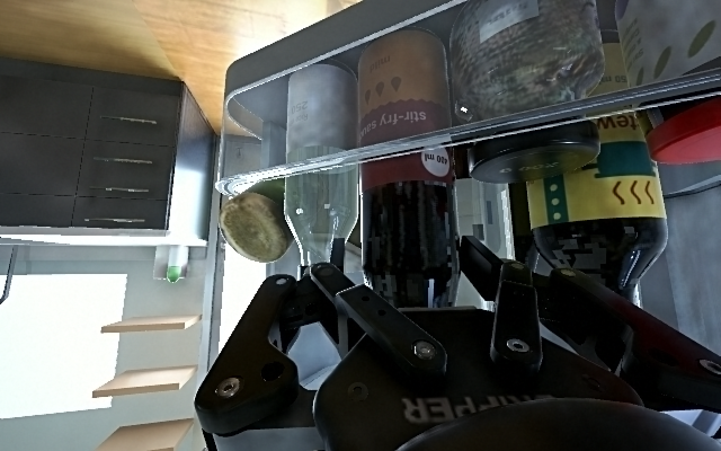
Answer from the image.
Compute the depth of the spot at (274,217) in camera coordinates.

0.185 m

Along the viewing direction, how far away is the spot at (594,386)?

0.068 m

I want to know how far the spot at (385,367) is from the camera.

0.074 m

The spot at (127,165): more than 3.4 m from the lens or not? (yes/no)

No

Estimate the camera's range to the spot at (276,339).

0.092 m

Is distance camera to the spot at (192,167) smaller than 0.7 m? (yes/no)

No

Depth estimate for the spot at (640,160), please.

0.147 m

